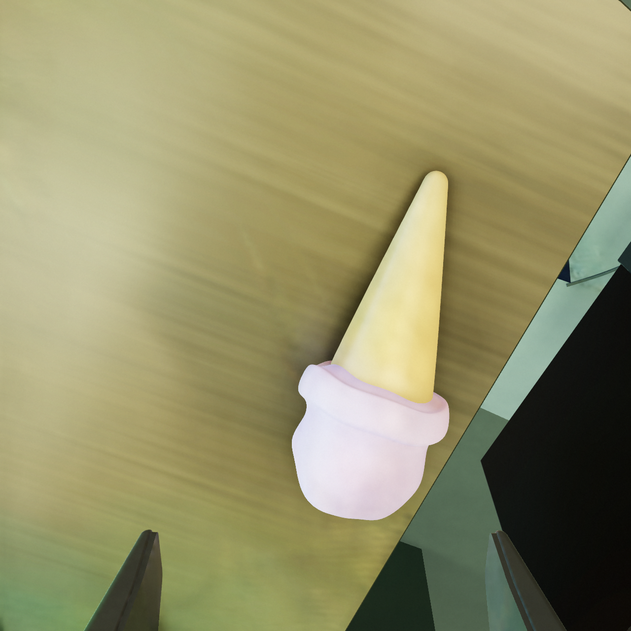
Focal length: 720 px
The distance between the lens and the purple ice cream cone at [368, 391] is 17 cm.
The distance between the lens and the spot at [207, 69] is 18 cm.
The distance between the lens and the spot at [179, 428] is 22 cm.
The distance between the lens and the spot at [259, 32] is 17 cm.
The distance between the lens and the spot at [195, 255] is 20 cm.
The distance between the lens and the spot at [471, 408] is 21 cm.
